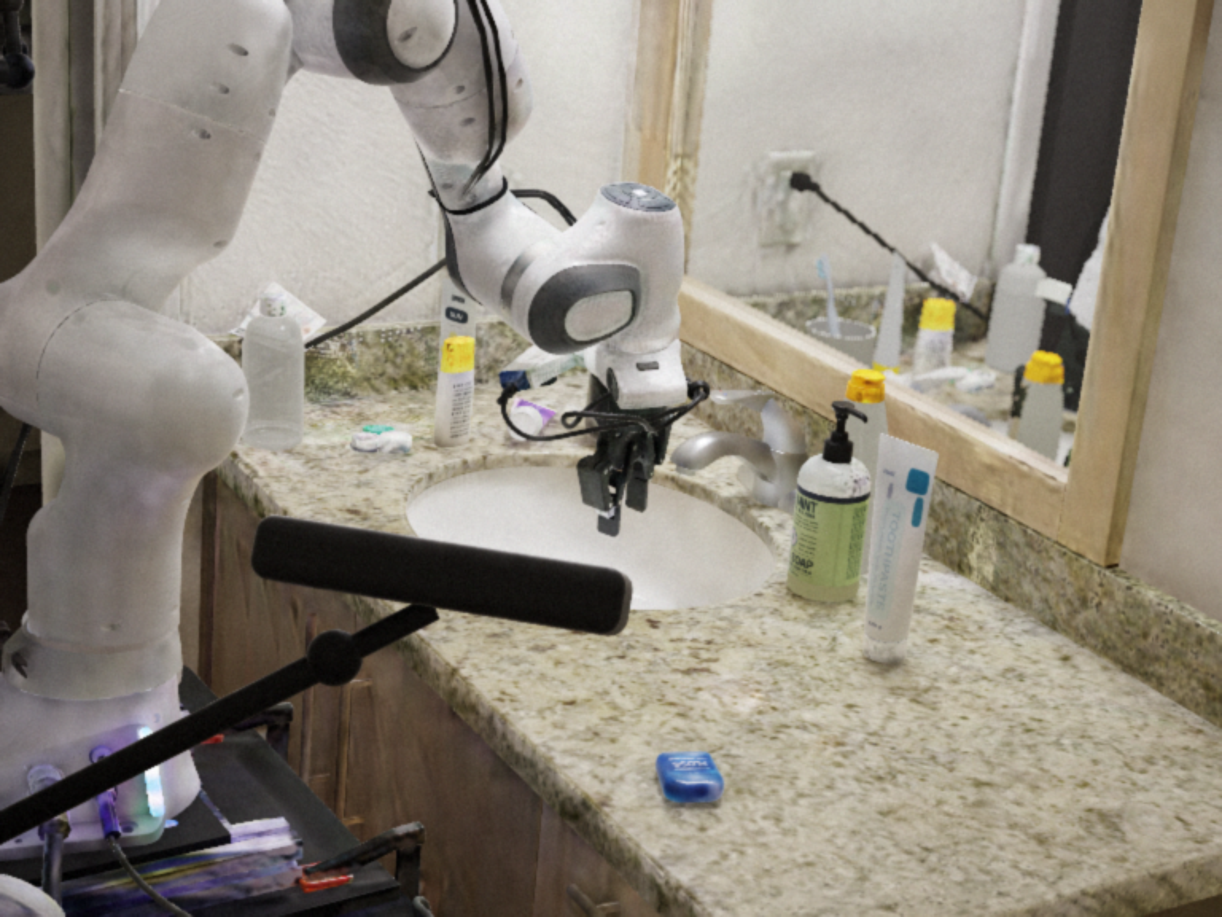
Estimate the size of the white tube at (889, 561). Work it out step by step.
True size ≈ 17.6 cm
Endpoints: (877, 639), (909, 442)
Size in the image = √((909 − 877)² + (639 − 442)²) = 200 px
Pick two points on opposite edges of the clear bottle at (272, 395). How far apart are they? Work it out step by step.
True size ≈ 14.1 cm
Endpoints: (272, 317), (272, 450)
Size in the image = 450 − 317 = 133 px
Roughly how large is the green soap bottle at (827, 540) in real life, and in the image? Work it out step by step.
True size ≈ 13.0 cm
Endpoints: (821, 601), (836, 463)
Size in the image = √((836 − 821)² + (601 − 463)²) = 139 px
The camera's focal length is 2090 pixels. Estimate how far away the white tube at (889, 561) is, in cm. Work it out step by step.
Depth = focal length × true size / size in the image = 2090 × 17.6 / 200 = 183.9 cm
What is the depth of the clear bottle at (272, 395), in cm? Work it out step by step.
Depth = focal length × true size / size in the image = 2090 × 14.1 / 133 = 221.6 cm
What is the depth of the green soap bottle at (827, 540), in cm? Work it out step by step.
Depth = focal length × true size / size in the image = 2090 × 13.0 / 139 = 195.5 cm
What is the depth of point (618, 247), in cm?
183.8
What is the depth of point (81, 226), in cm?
146.6
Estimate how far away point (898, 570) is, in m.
1.777
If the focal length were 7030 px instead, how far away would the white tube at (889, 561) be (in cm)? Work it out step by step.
Depth = focal length × true size / size in the image = 7030 × 17.6 / 200 = 618.6 cm
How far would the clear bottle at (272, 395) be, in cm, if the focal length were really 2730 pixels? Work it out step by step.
Depth = focal length × true size / size in the image = 2730 × 14.1 / 133 = 289.4 cm
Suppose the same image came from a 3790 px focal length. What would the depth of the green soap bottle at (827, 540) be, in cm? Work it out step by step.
Depth = focal length × true size / size in the image = 3790 × 13.0 / 139 = 354.5 cm
